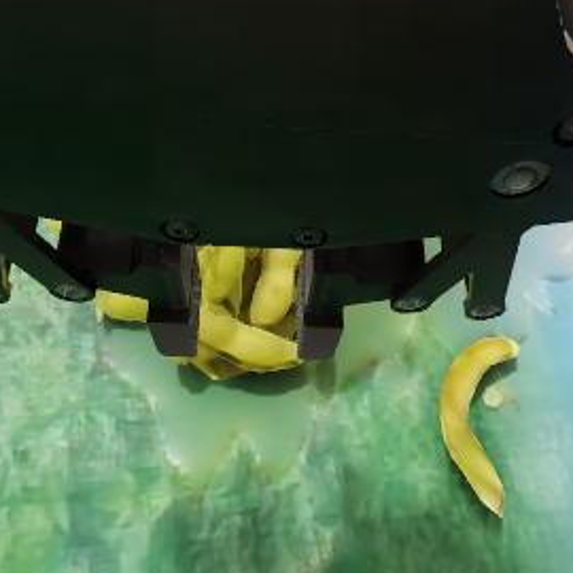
Seen from the camera, which is farther off, the pod at x=455, y=410 or the spot at pixel x=402, y=26?
The pod at x=455, y=410

Measure the pod at x=455, y=410 to the spot at pixel x=175, y=247, straight line. Use cm.
Approximately 11.7cm

Please report how much more distance separates the camera from the spot at pixel x=145, y=346 than from the spot at pixel x=7, y=552. Use cm.
Approximately 3.1cm

What's the camera's distance to the spot at pixel x=380, y=105? Use cm.
Approximately 5.2cm

Say whether the spot at pixel x=391, y=546 sits closer to the lens than the spot at pixel x=474, y=213 does. Write 1 for yes and 0 for no.
0

Measure the spot at pixel x=7, y=552 to the spot at pixel x=145, y=346, straight line. Use cm.
Approximately 7.1cm

From the camera, how far is the spot at pixel x=175, y=247? Use cm.
Approximately 9.3cm

Report the point-to-point distance between the spot at pixel x=474, y=213 and the spot at pixel x=380, y=105. Use cm.
Approximately 2.1cm

